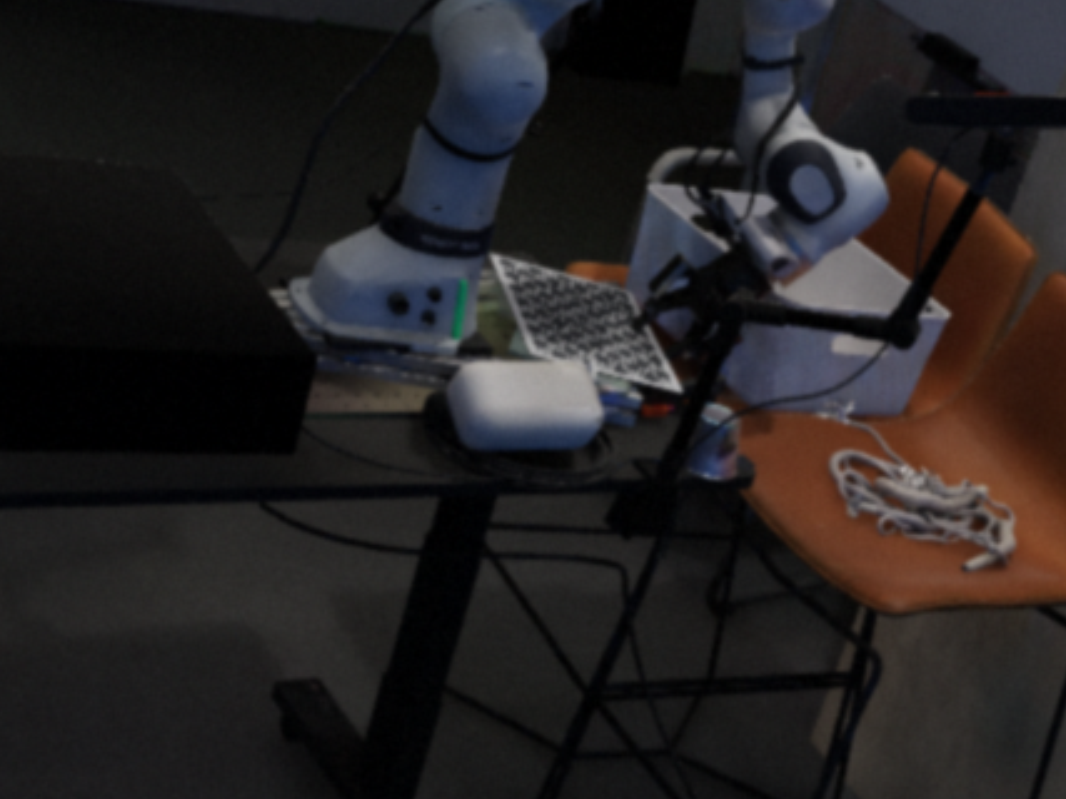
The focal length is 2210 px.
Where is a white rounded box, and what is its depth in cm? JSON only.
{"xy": [565, 410], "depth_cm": 243.4}
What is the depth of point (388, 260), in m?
2.50
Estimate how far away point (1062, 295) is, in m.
2.92
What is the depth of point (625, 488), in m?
2.52
